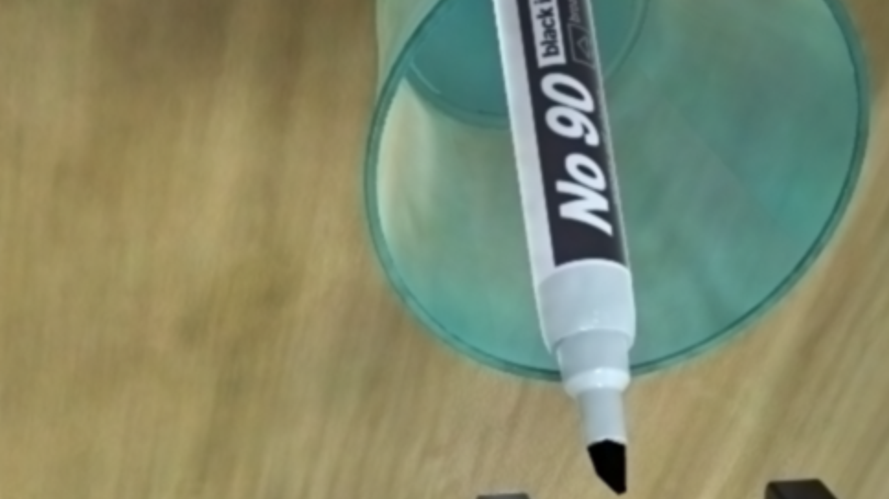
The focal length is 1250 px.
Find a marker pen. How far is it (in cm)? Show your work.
Pixel: (548, 138)
Edge pixels: (525, 224), (620, 210)
Size in pixels = √((620 − 525)² + (224 − 210)²) = 96 px
Physical size ≈ 1.6 cm
Distance from the camera = focal length × physical size / size in pixels = 1250 × 1.6 / 96 = 20.8 cm
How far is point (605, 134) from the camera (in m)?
0.22
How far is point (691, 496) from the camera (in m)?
0.35
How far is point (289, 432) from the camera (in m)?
0.31
